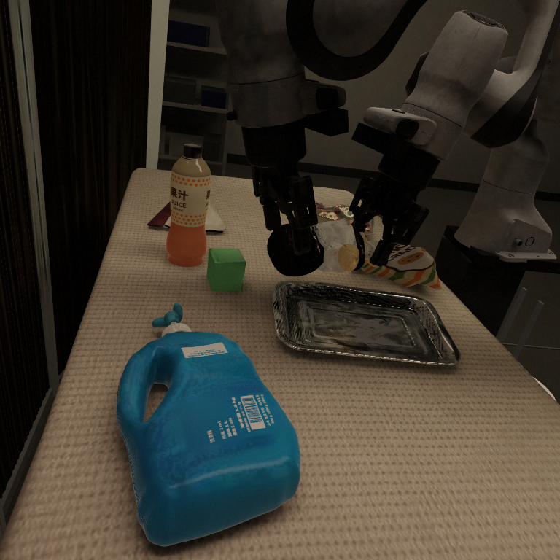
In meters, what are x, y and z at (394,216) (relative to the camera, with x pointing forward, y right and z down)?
(0.663, 0.165, -0.090)

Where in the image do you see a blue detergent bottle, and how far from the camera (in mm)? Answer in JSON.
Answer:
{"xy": [181, 460], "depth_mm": 362}

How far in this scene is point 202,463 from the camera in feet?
1.174

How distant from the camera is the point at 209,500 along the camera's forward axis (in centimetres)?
34.4

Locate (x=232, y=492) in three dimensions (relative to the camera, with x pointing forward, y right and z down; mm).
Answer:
(351, -36, 161)

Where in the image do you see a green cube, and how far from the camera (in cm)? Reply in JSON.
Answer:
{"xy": [224, 271], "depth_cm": 70.6}

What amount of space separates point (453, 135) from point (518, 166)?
0.409 meters

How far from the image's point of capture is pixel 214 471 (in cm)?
35.2

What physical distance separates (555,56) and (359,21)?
65.6 cm

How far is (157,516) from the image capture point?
33.9 centimetres

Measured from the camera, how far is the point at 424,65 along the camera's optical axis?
2.004 feet

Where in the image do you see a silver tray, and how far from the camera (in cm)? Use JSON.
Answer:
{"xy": [346, 317], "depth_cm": 70.7}

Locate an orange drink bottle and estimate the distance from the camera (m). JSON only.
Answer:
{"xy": [195, 181], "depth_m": 0.707}

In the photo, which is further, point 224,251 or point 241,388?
point 224,251

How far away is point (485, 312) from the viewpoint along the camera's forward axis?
3.520ft

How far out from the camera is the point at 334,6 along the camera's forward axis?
1.227 ft

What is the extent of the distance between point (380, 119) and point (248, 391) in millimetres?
384

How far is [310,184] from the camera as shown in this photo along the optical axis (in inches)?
20.87

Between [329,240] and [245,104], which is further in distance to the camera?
[329,240]

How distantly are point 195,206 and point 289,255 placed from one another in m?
0.205
